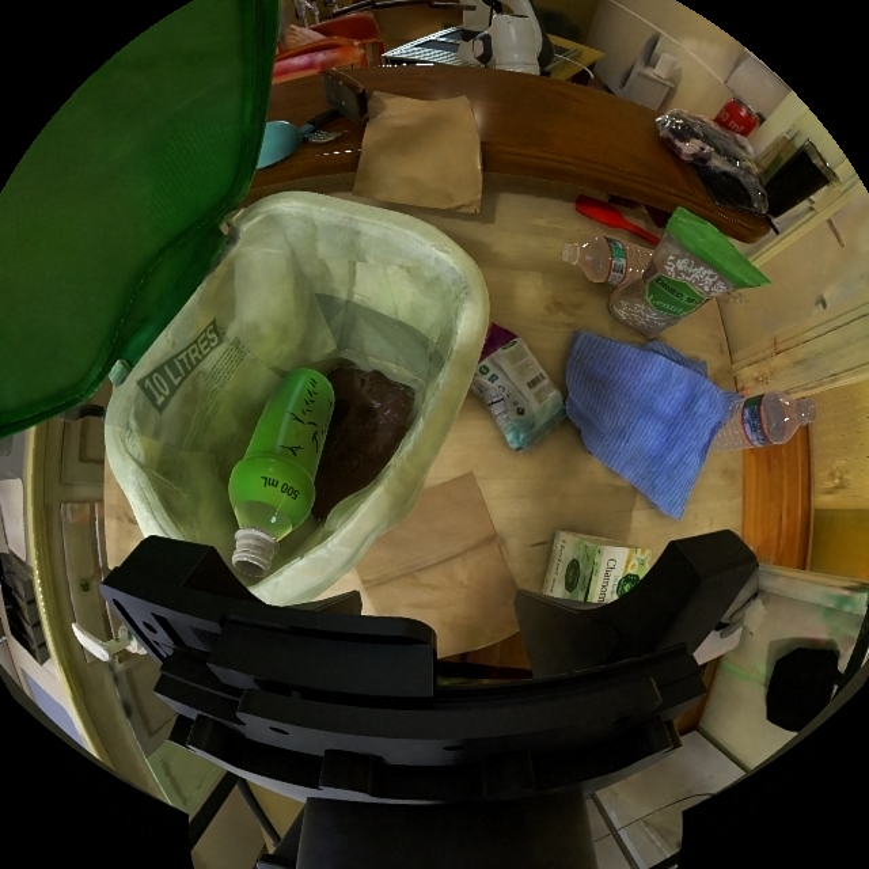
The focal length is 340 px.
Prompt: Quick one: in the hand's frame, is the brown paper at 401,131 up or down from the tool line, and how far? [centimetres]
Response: 32.9 cm up

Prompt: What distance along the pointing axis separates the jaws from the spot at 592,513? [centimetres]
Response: 20.7 cm

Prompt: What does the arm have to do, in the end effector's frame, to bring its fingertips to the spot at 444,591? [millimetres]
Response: 11 mm right, then 183 mm down, then 160 mm forward

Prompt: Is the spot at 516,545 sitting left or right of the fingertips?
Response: Right

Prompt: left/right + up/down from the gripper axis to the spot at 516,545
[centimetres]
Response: 9.6 cm right, then 13.9 cm down

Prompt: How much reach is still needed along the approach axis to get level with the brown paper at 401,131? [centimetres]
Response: 27.6 cm

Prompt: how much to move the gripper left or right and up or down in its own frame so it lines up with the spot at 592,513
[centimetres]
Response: 19.5 cm right, then 11.2 cm down

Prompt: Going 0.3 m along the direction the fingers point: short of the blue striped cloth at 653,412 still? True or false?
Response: False

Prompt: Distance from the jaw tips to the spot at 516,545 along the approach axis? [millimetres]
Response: 189 mm

